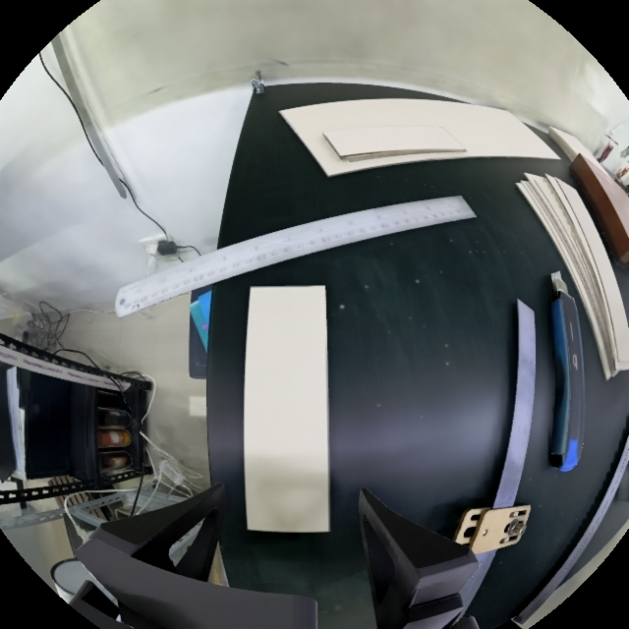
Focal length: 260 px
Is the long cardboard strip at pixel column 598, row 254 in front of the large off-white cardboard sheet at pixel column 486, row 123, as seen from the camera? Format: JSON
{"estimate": true}
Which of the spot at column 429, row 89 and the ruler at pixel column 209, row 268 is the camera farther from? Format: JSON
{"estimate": "spot at column 429, row 89"}
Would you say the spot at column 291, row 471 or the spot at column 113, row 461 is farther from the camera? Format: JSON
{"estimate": "spot at column 113, row 461"}
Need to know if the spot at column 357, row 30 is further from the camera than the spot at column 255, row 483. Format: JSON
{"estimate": true}
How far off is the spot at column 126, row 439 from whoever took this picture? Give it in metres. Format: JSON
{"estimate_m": 0.733}
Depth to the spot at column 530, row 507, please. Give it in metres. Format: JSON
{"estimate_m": 0.111}
